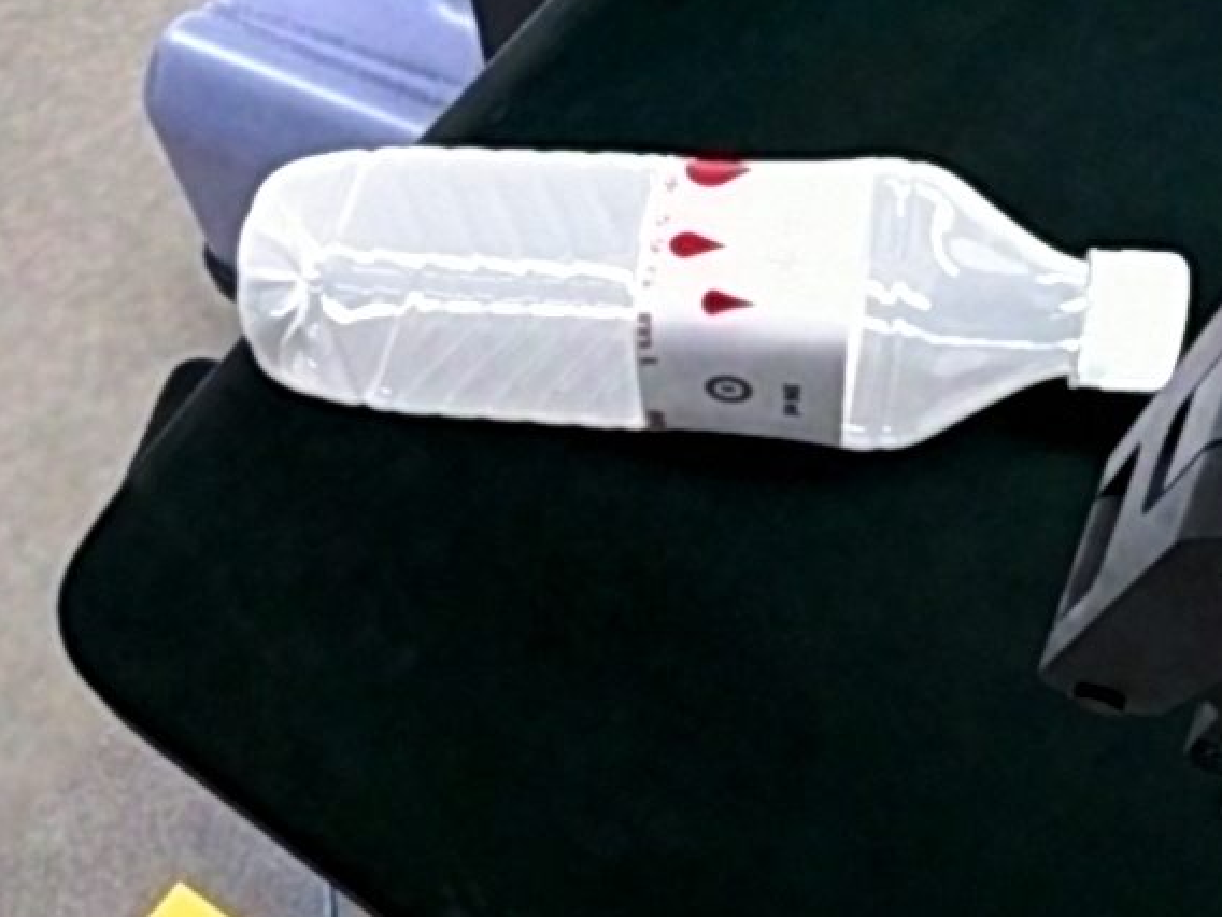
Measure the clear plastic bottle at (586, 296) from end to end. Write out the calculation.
Actual size: about 21.1 cm
Edges: (239, 287), (1120, 311)
Size in the image = sqrt((1120 - 239)^2 + (311 - 287)^2) = 881 px
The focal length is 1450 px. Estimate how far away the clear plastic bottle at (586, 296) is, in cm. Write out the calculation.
Distance from the camera = focal length * actual size / size in the image = 1450 * 21.1 / 881 = 34.7 cm
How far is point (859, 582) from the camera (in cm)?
35.4
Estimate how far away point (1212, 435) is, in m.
0.101
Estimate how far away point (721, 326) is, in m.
0.338
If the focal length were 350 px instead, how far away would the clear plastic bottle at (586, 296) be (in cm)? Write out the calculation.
Distance from the camera = focal length * actual size / size in the image = 350 * 21.1 / 881 = 8.4 cm
